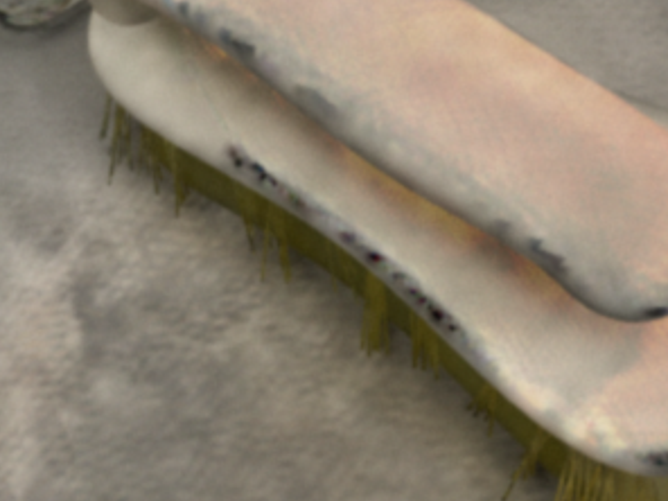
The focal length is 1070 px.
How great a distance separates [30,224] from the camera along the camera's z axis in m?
0.23

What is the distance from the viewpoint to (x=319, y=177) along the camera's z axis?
0.587ft

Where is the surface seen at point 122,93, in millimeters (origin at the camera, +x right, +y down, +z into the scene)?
(-38, -28, 192)

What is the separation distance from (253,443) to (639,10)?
121 mm

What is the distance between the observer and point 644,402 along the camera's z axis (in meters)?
0.16

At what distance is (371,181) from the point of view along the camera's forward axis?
178 mm

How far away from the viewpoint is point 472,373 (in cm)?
19.0

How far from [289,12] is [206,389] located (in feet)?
0.30

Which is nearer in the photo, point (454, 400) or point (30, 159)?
point (454, 400)

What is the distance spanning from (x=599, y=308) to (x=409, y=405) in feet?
0.26

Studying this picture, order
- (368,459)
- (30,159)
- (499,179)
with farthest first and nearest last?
(30,159)
(368,459)
(499,179)

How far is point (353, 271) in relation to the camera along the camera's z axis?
0.653 feet

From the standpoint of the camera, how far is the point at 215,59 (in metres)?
0.19

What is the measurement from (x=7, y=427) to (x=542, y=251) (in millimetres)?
131

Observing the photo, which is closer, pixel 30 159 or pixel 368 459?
pixel 368 459

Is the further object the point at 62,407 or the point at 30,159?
the point at 30,159

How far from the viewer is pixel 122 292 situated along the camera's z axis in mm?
225

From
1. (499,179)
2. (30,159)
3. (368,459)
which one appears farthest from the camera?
(30,159)

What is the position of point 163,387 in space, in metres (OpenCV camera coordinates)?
(-0.034, 0.027, 0.216)

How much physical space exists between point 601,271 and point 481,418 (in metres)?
0.08

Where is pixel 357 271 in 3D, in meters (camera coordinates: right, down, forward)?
(0.004, 0.004, 0.201)

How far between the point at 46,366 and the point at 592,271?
0.428ft

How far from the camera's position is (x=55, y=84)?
24.7cm
